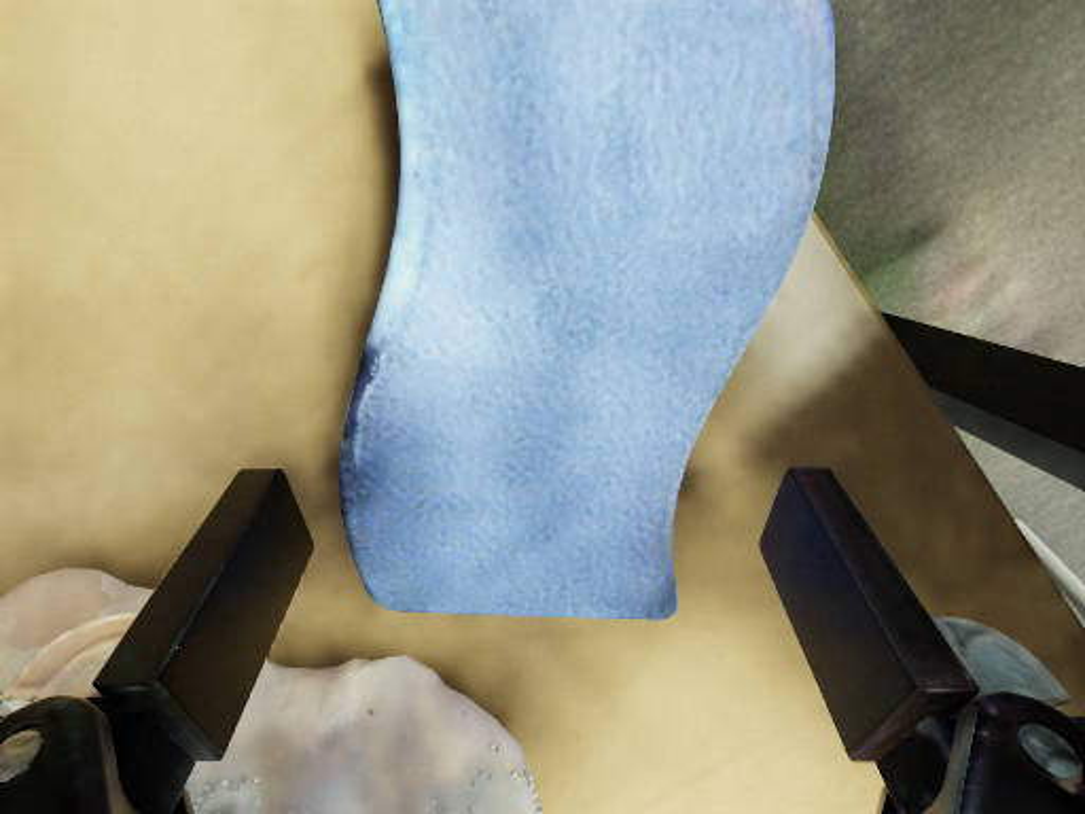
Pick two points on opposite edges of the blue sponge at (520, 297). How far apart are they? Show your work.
Actual span ≈ 6.0 cm
Endpoints: (381, 286), (762, 318)
Span in the image = sqrt((762 - 381)^2 + (318 - 286)^2) = 382 px
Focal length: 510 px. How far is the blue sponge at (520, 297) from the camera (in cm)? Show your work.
Depth = focal length * actual span / span in the image = 510 * 6.0 / 382 = 8.0 cm
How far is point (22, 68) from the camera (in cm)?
8.6
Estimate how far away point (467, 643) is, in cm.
13.0
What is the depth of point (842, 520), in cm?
7.5
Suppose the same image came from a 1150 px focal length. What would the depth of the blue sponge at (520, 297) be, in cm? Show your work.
Depth = focal length * actual span / span in the image = 1150 * 6.0 / 382 = 18.1 cm
